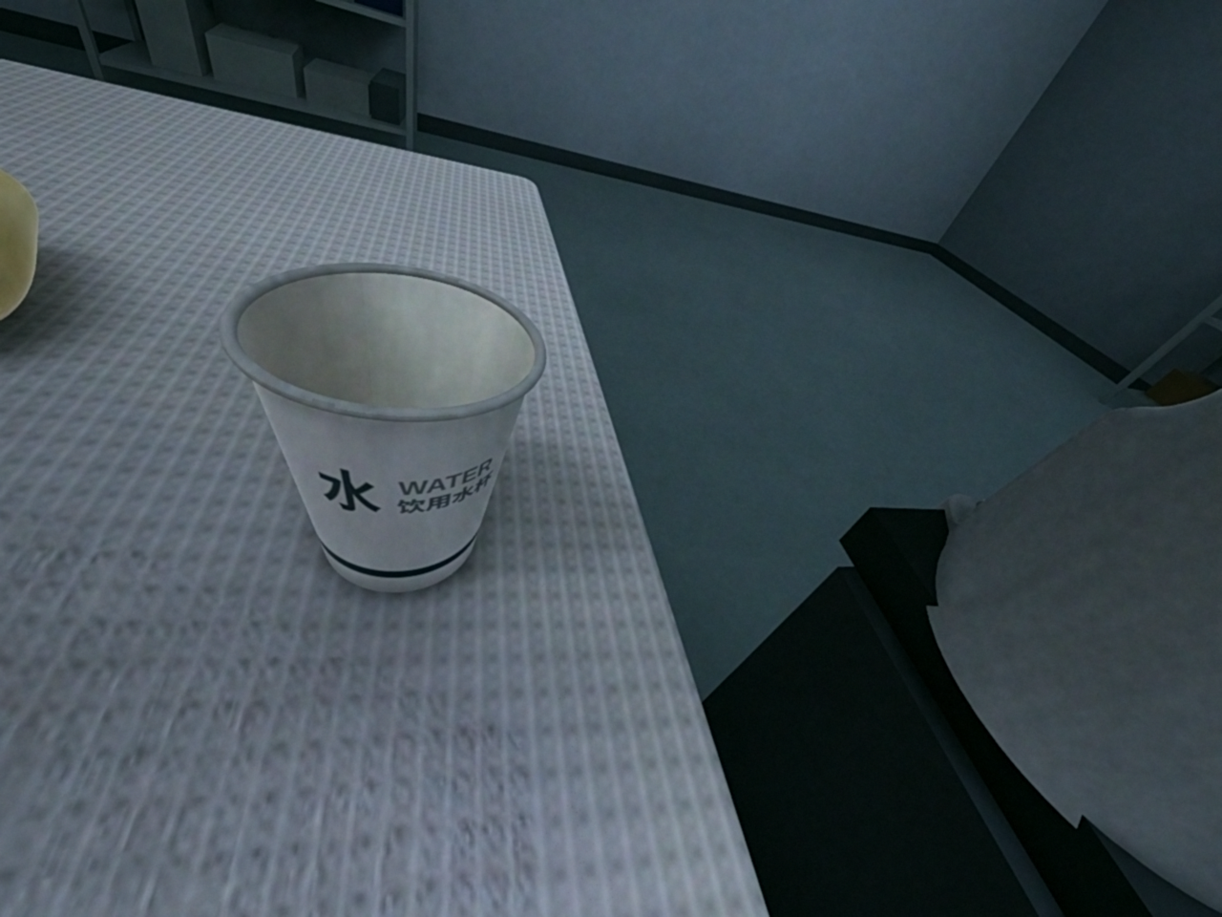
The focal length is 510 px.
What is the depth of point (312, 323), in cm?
14.5
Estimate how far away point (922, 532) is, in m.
0.231
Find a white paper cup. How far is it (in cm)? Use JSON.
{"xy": [377, 431], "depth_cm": 11.3}
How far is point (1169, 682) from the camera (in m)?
0.139
